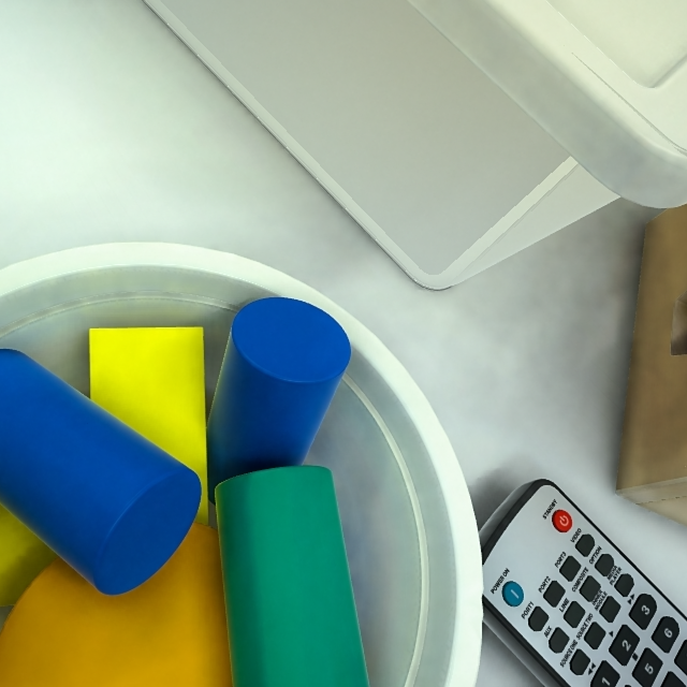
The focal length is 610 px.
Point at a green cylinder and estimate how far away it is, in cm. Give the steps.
Position in the image: (258, 519)
Opposite edges: (223, 586), (349, 574)
Size in the image = √((349 − 223)² + (586 − 574)²) = 127 px
Physical size ≈ 2.9 cm
Depth = focal length × physical size ÷ size in the image = 610 × 2.9 ÷ 127 = 13.9 cm
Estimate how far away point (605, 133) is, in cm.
13.3
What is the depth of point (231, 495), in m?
0.143
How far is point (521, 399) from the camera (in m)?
0.241
